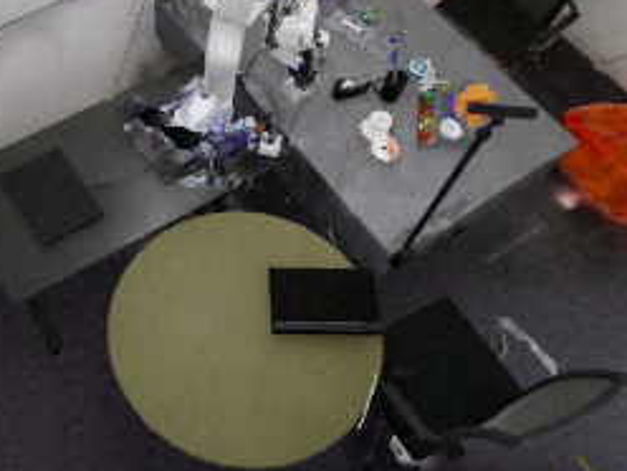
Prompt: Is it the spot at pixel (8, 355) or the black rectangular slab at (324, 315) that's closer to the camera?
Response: The black rectangular slab at (324, 315).

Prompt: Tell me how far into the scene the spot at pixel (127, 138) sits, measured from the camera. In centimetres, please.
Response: 230 cm.

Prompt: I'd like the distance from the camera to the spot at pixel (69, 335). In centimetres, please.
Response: 256 cm.

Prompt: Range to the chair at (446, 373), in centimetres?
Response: 241 cm.

